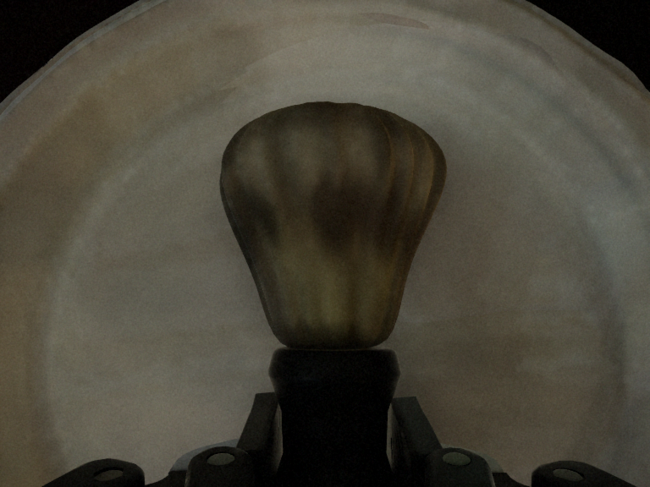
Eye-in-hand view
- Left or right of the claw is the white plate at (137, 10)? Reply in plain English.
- Easy: left.
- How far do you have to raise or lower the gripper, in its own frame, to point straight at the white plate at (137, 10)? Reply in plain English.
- Go 12.3 centimetres up.
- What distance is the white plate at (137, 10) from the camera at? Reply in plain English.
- Close to 19.0 centimetres.
